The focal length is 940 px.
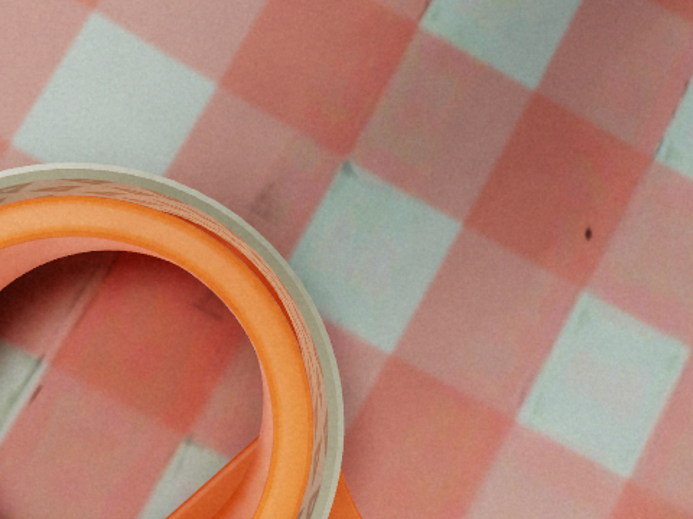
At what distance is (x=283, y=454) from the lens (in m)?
0.15

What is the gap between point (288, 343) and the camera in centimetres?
14.8

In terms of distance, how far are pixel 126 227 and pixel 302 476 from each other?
0.05m

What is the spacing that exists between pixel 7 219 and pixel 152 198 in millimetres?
25

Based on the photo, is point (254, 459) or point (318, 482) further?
point (254, 459)

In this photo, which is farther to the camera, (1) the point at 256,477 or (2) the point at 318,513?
(1) the point at 256,477

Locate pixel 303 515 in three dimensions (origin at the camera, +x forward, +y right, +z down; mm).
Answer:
(153, -7, 41)

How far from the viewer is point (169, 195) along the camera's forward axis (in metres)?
0.14

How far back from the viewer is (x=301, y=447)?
0.485 ft

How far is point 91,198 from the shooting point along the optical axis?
146 millimetres

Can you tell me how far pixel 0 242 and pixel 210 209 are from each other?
0.03 metres

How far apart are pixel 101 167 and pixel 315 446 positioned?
0.194 feet

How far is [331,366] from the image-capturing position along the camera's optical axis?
14.7 centimetres

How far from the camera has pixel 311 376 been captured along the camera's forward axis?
0.17m

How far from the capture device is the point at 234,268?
148mm

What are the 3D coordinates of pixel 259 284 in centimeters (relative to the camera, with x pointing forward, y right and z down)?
(14.8, -1.4, 0.4)

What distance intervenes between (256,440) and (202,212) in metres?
0.06

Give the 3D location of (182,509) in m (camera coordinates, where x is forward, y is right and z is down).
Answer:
(0.187, -0.032, 0.049)

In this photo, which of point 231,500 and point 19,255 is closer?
point 19,255

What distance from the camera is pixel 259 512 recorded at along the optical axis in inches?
5.80
